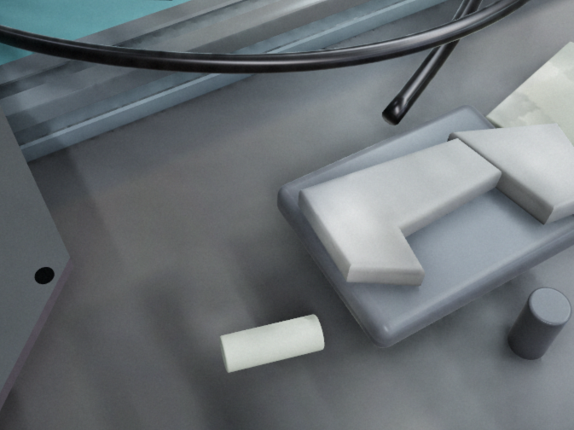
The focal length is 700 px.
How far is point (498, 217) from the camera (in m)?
0.161
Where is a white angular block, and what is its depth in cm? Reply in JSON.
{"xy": [426, 235], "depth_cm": 15.8}
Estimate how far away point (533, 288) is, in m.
0.172
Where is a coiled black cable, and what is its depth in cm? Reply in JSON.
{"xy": [460, 21], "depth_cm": 18.0}
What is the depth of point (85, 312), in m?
0.169
